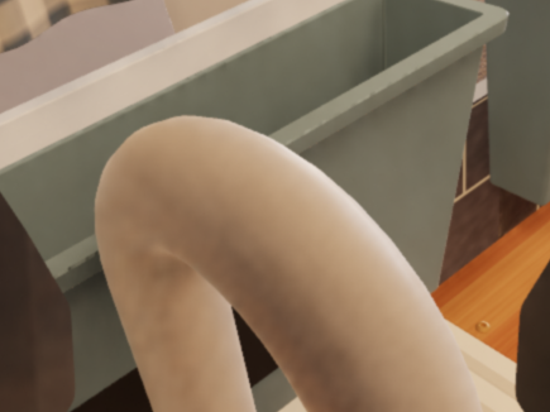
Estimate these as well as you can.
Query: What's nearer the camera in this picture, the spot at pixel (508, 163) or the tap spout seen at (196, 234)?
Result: The tap spout seen at (196, 234)
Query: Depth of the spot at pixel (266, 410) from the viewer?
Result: 0.306 meters
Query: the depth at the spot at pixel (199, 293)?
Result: 0.185 meters
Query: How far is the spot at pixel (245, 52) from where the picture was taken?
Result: 0.272 meters
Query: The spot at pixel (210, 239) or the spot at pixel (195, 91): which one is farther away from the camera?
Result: The spot at pixel (195, 91)
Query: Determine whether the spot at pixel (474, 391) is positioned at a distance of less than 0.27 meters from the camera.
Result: Yes
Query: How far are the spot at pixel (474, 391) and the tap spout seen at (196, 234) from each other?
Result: 0.051 meters
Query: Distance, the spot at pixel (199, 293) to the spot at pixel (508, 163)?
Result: 0.247 meters
